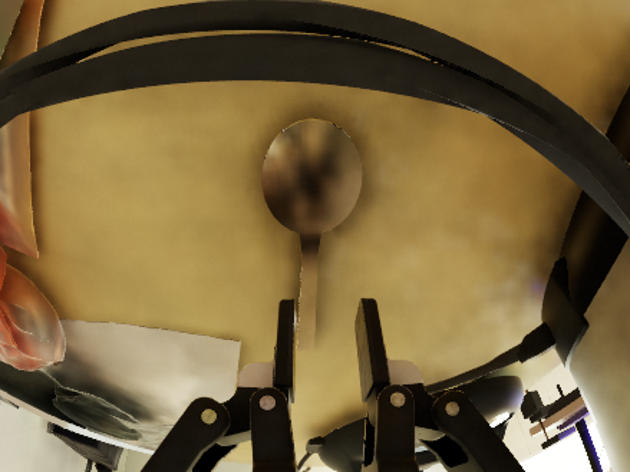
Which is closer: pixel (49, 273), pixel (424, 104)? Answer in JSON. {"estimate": "pixel (424, 104)"}
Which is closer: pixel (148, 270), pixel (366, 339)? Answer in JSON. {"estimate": "pixel (366, 339)"}
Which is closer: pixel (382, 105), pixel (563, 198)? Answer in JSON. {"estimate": "pixel (382, 105)"}
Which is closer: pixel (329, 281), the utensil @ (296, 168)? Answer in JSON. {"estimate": "utensil @ (296, 168)"}
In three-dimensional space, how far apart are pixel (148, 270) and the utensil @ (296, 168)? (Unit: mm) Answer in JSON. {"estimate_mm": 86}
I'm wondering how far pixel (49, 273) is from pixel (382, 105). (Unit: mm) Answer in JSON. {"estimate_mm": 187}
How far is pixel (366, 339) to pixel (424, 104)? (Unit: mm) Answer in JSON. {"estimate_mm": 85}
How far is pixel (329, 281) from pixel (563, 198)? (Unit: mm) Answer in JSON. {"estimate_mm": 133}
